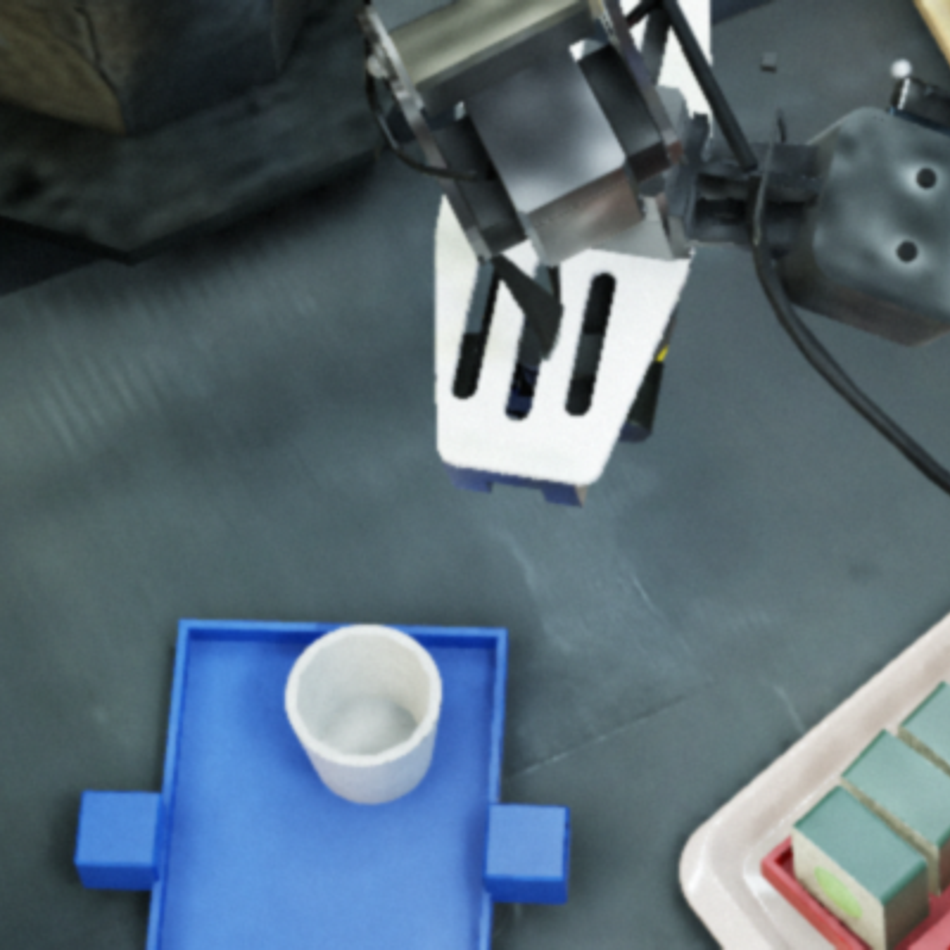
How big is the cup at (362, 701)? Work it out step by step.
Physical size ~ 5.3 cm
Edge pixels: (346, 797), (375, 624)
Size in the image = sqrt((375 - 346)**2 + (797 - 624)**2) = 175 px
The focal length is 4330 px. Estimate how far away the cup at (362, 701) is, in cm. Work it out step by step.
Depth = focal length * physical size / size in the image = 4330 * 5.3 / 175 = 131.1 cm
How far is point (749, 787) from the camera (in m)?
1.28
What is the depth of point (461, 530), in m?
1.34
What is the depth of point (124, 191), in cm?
136.7
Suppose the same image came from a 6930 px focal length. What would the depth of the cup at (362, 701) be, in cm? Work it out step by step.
Depth = focal length * physical size / size in the image = 6930 * 5.3 / 175 = 209.9 cm
